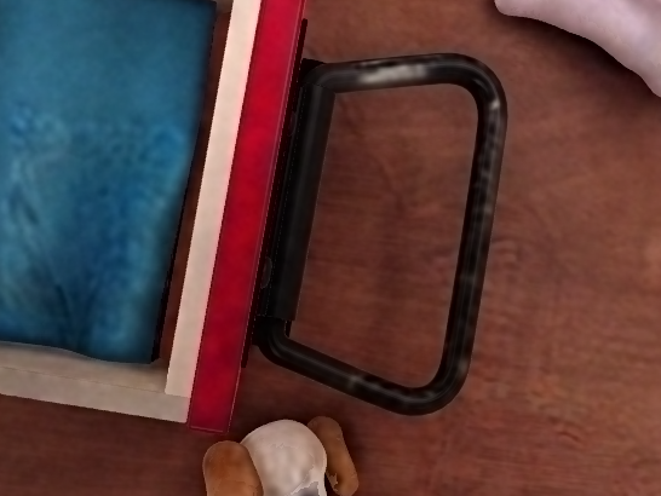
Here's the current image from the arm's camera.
[INFO] measured depth of the point at (6, 144): 19.2 cm
[INFO] the pink plush toy at pixel (655, 21) distance from viewpoint: 23.5 cm
[INFO] nearer the camera, the point at (426, 103) or the point at (127, 347): the point at (127, 347)
[INFO] camera-nearest of the point at (379, 276) and the point at (298, 131): the point at (298, 131)
[INFO] the point at (581, 125) depth from viewpoint: 25.2 cm
